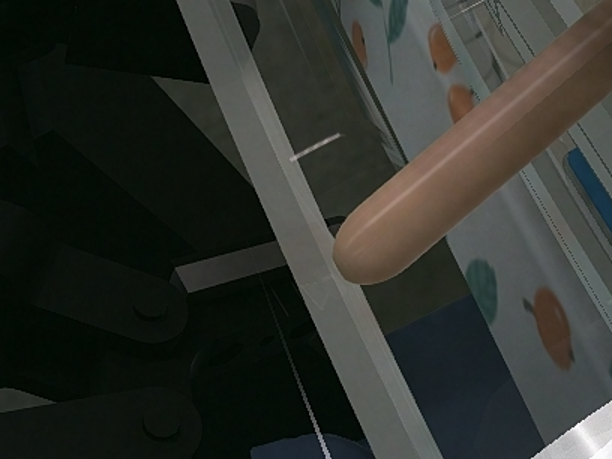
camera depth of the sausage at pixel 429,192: 14.0 cm
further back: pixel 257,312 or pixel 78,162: pixel 78,162
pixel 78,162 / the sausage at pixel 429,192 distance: 30.5 cm
